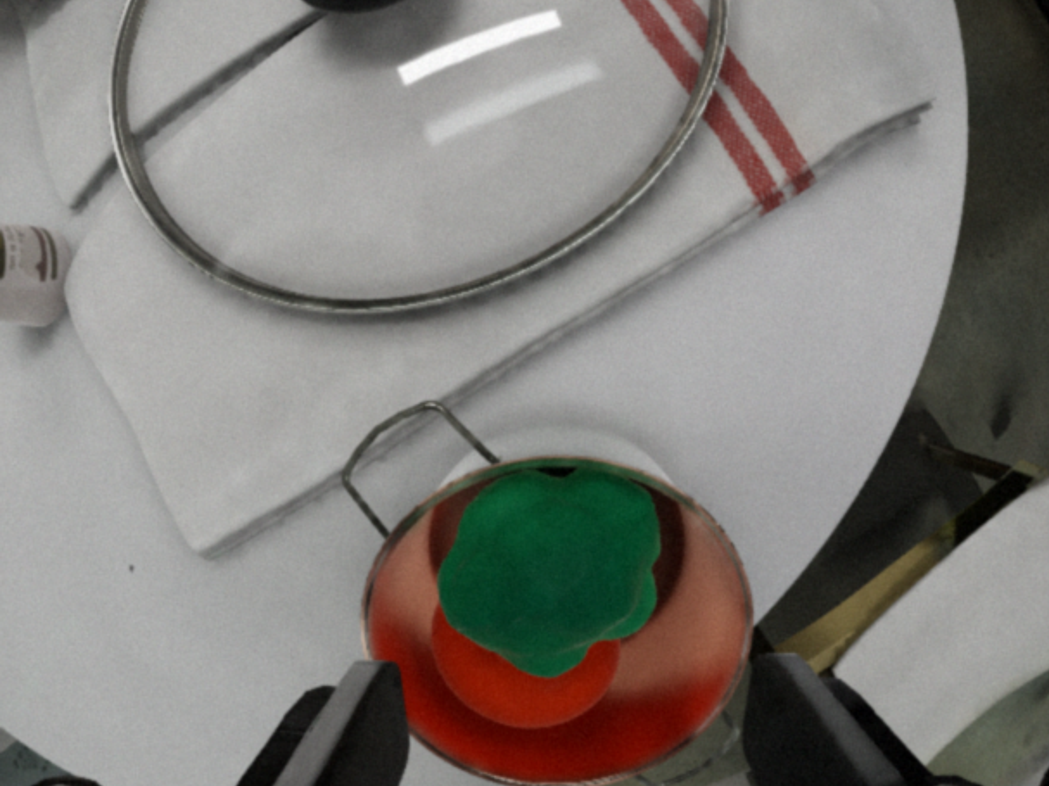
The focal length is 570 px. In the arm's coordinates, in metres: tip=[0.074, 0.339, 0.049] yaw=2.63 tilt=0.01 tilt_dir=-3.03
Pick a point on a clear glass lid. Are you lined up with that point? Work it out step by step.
Clear glass lid: pixel (458, 85)
Spot straight below the gripper: (570, 632)
Error right in the picture ≈ -0.030 m
Error up in the picture ≈ 0.135 m
Picture right, in the arm's axes = (cos(yaw), sin(yaw)) = (cos(2.63), sin(2.63)) = (-0.872, 0.490)
Picture up, in the arm's axes = (-sin(yaw), cos(yaw)) = (-0.490, -0.872)
Move = error right * picture right + error up * picture up = -0.030 * (-0.872, 0.490) + 0.135 * (-0.490, -0.872) = (-0.040, -0.132) m
Goal = tip + move = (0.074, 0.339) + (-0.040, -0.132) = (0.034, 0.207) m
Distance to move = sqrt((-0.040)^2 + (-0.132)^2) = 0.138 m
Lined up (within 0.02 m)? 0.138 >= 0.02, so no
